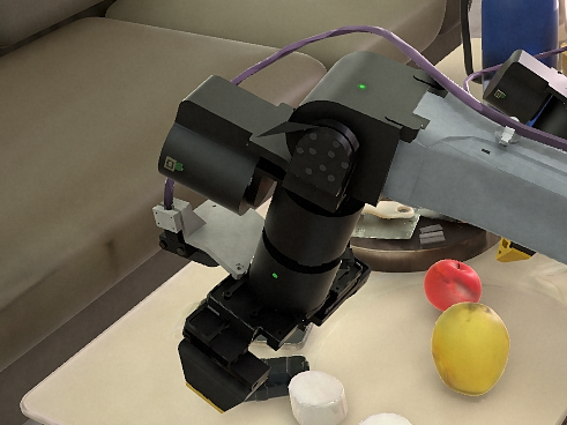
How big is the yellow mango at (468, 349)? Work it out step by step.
True size: about 10.4 cm
Edge pixels: (460, 392), (478, 303)
Apparent size = sqrt((478 - 460)^2 + (392 - 303)^2) = 91 px
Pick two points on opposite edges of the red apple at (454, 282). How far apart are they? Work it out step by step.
True size: about 7.1 cm
Edge pixels: (423, 291), (477, 276)
Apparent size = sqrt((477 - 423)^2 + (291 - 276)^2) = 56 px
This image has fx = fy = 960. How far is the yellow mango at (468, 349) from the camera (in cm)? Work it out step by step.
Distance = focal length * true size / apparent size = 960 * 10.4 / 91 = 109.7 cm
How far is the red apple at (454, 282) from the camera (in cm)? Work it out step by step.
Distance = focal length * true size / apparent size = 960 * 7.1 / 56 = 121.7 cm
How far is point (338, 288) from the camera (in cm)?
68.3
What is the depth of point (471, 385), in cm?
109.8
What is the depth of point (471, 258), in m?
1.339
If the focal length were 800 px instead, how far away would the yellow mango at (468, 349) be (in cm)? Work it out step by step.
Distance = focal length * true size / apparent size = 800 * 10.4 / 91 = 91.4 cm
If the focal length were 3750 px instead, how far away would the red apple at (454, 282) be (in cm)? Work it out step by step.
Distance = focal length * true size / apparent size = 3750 * 7.1 / 56 = 475.4 cm
